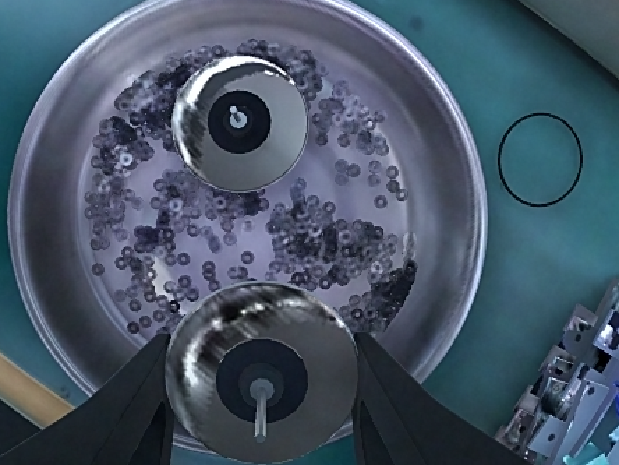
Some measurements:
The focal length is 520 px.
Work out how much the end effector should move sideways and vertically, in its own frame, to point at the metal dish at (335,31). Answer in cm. Right: 2.0 centimetres; up: 5.8 centimetres.
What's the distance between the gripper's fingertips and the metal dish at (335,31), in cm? 8.7 centimetres.
